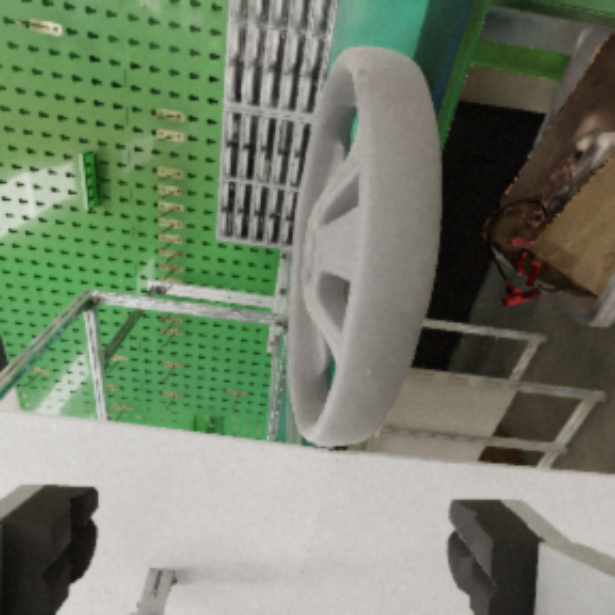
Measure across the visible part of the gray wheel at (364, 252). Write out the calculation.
Actual size: about 22.5 cm
Endpoints: (350, 444), (380, 47)
Size in the image = sqrt((380 - 350)^2 + (444 - 47)^2) = 398 px
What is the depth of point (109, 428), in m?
0.413
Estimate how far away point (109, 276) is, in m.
1.277
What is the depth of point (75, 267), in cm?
126.4
